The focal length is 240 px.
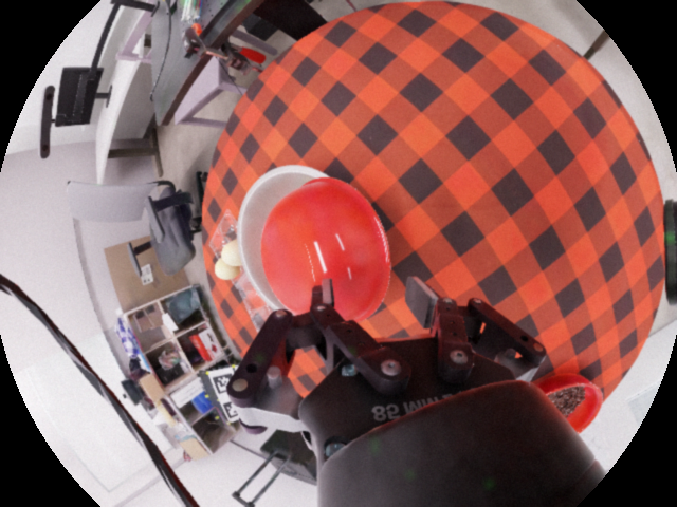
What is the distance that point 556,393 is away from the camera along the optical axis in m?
0.209

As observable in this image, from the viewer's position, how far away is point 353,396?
0.068 m

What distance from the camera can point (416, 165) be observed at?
0.851 ft

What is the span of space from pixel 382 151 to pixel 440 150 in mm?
71

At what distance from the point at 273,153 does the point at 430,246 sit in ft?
0.885

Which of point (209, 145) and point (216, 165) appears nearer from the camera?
point (216, 165)

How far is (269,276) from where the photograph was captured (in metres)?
0.247

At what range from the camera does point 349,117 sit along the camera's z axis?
279 mm

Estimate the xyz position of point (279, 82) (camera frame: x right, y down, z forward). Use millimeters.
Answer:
(-94, -274, 309)

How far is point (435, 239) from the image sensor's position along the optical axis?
0.890 ft

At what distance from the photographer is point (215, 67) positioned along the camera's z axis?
73.5 centimetres

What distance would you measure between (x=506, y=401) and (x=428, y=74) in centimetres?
31.7

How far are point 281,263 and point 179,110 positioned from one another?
129.9cm

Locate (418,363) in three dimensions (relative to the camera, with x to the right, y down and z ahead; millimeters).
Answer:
(31, 42, 82)

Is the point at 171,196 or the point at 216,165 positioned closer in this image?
the point at 216,165

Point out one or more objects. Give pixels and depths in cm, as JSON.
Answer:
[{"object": "red bowl", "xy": [549, 388], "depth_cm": 19.1}]

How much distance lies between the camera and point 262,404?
6.8cm

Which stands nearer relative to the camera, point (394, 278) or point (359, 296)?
point (359, 296)
